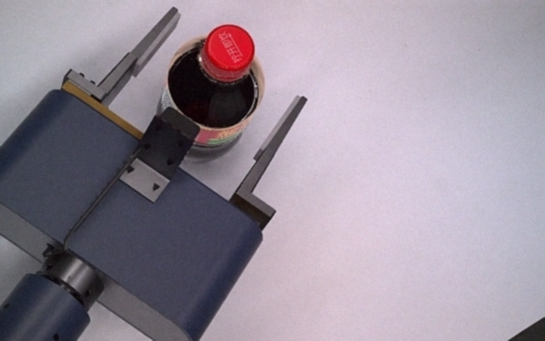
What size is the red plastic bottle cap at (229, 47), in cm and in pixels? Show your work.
Actual size ≈ 3.1 cm
Edge pixels: (220, 75), (237, 25)
Size in pixels = sqrt((237 - 220)^2 + (75 - 25)^2) = 53 px
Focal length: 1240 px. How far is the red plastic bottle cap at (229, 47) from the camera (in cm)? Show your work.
Distance = focal length * actual size / size in pixels = 1240 * 3.1 / 53 = 72.5 cm
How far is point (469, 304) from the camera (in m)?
0.877
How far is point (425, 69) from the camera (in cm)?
91.8
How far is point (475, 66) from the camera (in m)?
0.927
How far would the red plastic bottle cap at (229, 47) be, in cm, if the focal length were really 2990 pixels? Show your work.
Distance = focal length * actual size / size in pixels = 2990 * 3.1 / 53 = 174.9 cm
